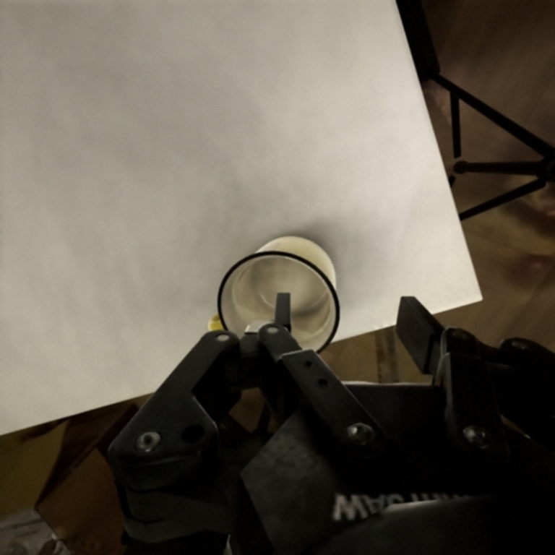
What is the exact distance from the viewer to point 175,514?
2.91 inches

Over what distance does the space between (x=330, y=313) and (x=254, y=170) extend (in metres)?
0.152

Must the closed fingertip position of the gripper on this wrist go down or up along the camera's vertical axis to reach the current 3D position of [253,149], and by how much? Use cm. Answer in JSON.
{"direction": "up", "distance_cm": 13.4}

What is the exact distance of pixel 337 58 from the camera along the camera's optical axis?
262 mm

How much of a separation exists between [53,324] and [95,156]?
0.227 metres

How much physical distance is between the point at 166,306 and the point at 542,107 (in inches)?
41.27

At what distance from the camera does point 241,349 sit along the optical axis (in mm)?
121

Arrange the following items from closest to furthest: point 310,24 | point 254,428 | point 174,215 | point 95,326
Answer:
point 310,24, point 174,215, point 95,326, point 254,428

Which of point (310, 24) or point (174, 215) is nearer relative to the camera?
point (310, 24)

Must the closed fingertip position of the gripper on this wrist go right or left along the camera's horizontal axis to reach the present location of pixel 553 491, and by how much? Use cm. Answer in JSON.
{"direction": "right", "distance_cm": 2.1}

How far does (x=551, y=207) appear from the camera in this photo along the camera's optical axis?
904 mm

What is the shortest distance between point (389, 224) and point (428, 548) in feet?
0.932

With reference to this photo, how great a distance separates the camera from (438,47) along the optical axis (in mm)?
834

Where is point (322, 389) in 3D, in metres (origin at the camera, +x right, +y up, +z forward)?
(0.012, -0.030, 0.085)

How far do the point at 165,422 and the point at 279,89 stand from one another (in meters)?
0.281

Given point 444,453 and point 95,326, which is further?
point 95,326

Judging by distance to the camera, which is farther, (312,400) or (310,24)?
(310,24)

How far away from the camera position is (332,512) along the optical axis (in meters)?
0.062

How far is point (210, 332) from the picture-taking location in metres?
0.121

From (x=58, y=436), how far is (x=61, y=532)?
0.938ft

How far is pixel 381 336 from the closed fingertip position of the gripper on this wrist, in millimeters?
1026

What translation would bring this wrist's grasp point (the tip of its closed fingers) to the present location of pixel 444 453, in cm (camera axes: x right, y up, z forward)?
(0.3, -2.4, -9.8)

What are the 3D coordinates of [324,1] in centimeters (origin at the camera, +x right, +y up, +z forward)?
(3.6, 21.6, 25.2)

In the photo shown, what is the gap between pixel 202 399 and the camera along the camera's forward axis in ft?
0.317

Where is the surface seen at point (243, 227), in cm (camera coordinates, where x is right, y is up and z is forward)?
(-3.4, 5.0, 32.4)

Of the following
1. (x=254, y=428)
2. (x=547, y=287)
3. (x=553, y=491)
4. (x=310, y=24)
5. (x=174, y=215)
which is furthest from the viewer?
(x=254, y=428)

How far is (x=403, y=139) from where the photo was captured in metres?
0.271
